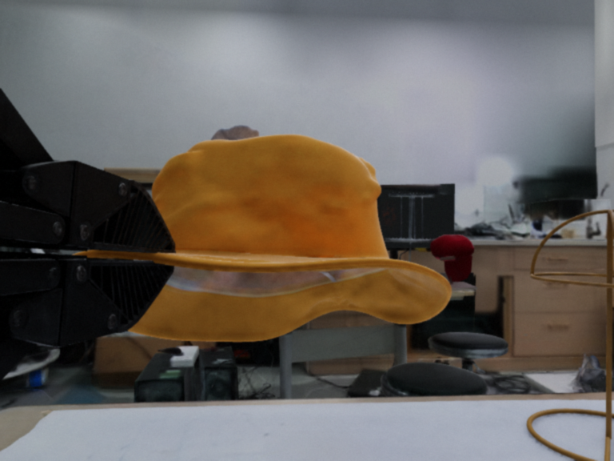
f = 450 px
depth of the spot at pixel x=23, y=334: 4.4 in
camera-to-brown wire hat stand located at x=535, y=415 distance: 21.8 in
depth to the spot at pixel x=177, y=158: 8.9 in
camera depth of the spot at pixel x=78, y=177: 5.1 in
the spot at pixel x=157, y=185 camera depth: 9.1 in
